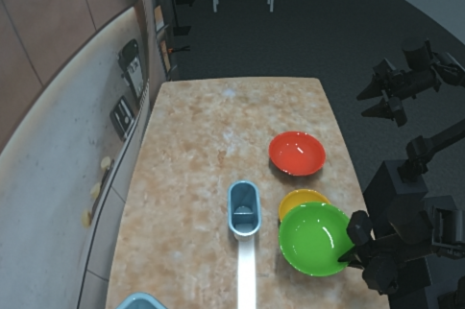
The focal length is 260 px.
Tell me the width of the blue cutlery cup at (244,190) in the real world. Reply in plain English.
Around 7.6 centimeters, I'd say.
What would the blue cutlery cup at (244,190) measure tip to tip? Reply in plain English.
It measures roughly 15.1 centimeters.
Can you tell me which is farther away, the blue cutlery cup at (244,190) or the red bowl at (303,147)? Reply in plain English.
The red bowl is further away.
